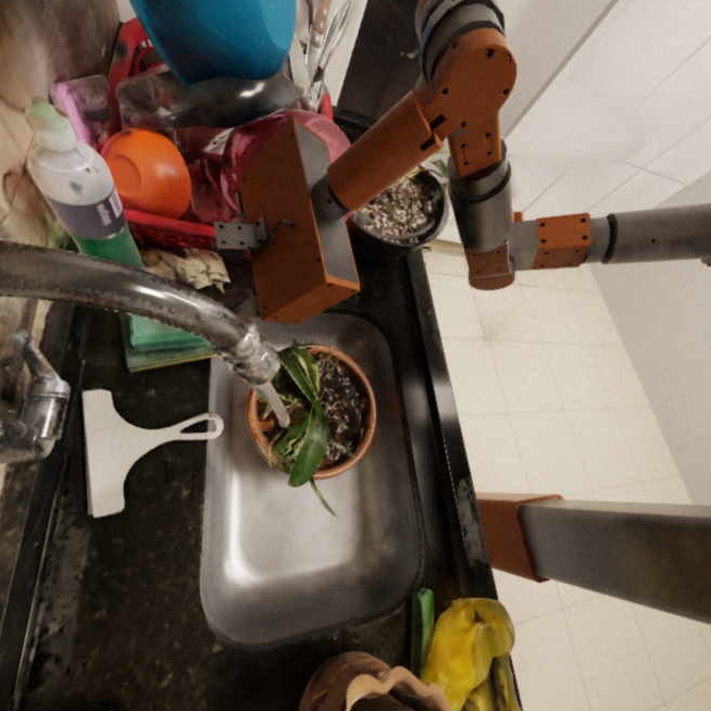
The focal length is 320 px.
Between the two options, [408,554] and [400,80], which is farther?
[400,80]

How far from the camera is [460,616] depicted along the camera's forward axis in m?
0.424

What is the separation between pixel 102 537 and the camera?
361 millimetres

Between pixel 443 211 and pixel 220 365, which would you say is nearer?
pixel 220 365

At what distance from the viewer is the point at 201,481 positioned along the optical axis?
41.6 cm

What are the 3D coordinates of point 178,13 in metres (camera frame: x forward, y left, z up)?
(0.313, 0.180, 0.347)

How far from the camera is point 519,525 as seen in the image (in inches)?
25.62

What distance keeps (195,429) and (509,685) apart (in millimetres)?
517

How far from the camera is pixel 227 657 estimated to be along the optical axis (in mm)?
367

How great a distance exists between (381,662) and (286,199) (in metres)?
0.487

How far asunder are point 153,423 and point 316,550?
1.127 ft

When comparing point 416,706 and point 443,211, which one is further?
point 443,211

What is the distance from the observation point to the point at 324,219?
0.864 ft

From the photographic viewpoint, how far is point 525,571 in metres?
0.635

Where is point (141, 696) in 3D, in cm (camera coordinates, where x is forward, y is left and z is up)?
(33.1, 22.2, -35.1)

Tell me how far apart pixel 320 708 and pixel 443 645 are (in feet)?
0.558

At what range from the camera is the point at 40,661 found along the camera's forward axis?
31.4cm
